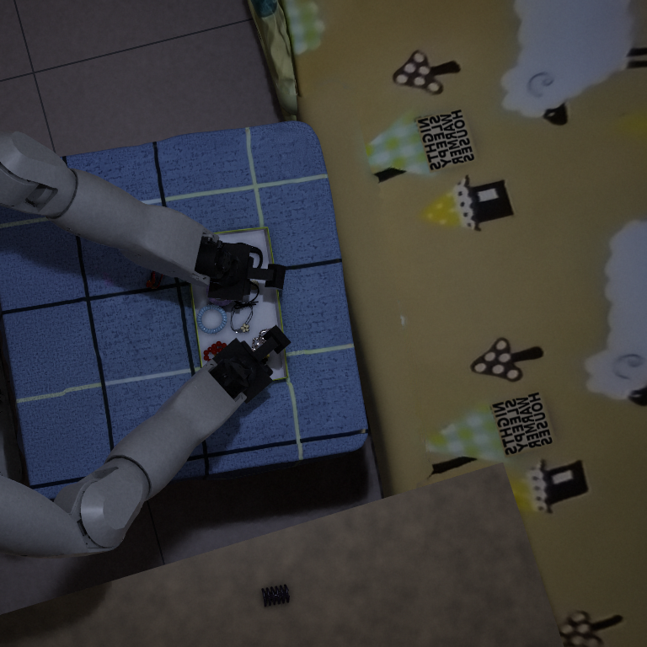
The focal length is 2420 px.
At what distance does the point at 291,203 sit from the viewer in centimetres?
449.5

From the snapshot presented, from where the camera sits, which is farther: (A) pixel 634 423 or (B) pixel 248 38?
(B) pixel 248 38

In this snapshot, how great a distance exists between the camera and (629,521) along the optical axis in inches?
179.72

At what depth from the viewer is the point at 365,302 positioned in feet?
14.945

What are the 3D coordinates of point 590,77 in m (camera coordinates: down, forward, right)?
(-0.473, 4.644, 0.511)

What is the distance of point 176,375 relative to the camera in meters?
4.443

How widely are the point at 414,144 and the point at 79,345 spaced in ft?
2.438

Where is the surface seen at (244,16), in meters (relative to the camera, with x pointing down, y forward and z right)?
(-0.635, 5.010, -0.163)

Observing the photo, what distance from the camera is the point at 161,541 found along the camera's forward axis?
4.888m

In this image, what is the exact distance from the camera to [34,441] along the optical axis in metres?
4.404

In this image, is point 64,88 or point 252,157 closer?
point 252,157

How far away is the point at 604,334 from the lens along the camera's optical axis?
4605 millimetres

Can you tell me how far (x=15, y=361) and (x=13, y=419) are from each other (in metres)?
0.262

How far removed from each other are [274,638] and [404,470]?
47.6cm

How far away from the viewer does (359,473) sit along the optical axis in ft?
16.212

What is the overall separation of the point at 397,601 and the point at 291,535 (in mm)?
219

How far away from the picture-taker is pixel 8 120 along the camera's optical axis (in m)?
4.939

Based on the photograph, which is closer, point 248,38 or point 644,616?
point 644,616

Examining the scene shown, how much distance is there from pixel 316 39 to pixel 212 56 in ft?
1.524

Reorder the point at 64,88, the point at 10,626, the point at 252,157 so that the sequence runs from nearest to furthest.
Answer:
1. the point at 10,626
2. the point at 252,157
3. the point at 64,88

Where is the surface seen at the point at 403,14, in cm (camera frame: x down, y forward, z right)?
(-58.7, 460.4, 15.3)

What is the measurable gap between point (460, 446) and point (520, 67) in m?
0.735

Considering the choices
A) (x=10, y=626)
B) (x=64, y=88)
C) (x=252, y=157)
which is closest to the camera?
(x=10, y=626)
